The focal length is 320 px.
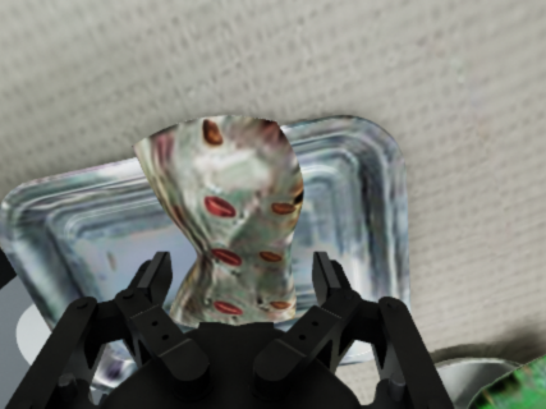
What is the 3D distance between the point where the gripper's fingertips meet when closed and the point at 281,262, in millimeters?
25

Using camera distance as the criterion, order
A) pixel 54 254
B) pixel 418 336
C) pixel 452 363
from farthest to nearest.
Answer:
1. pixel 452 363
2. pixel 54 254
3. pixel 418 336

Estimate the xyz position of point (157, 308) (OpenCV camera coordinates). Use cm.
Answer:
(-4.7, 4.3, 12.7)

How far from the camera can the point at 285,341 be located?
11.4 cm

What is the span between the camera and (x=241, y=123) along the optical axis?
164 millimetres

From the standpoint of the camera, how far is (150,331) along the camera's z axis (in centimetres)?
11.5

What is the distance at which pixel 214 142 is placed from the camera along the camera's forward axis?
16.2 centimetres

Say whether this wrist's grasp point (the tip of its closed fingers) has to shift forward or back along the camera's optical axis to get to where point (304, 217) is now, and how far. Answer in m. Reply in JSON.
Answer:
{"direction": "forward", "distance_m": 0.028}

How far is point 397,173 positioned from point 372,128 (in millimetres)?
33

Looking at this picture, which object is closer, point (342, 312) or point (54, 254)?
point (342, 312)

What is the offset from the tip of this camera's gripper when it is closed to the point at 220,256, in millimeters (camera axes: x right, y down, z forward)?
(-13, -2, -2)

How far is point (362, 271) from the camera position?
0.801ft

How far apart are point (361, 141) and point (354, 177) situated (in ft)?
0.103

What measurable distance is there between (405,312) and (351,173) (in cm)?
10.1

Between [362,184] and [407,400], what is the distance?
137 millimetres

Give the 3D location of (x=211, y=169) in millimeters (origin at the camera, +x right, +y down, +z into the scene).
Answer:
(-32, -19, 165)

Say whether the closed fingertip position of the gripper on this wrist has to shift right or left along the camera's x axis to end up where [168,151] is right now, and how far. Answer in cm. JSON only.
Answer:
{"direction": "left", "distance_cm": 3.6}

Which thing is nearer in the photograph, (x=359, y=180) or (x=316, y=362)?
(x=316, y=362)

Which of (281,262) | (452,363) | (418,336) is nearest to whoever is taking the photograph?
(418,336)

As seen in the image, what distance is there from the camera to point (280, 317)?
0.750 feet

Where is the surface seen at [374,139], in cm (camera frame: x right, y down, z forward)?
(5.9, -3.8, 18.9)

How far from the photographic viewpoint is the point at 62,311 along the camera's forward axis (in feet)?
0.752

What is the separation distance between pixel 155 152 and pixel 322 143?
100 millimetres

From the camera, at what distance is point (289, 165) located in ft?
0.560

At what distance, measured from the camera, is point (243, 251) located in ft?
0.627

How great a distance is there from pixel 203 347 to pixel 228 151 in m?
0.094

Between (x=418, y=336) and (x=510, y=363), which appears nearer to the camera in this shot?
(x=418, y=336)
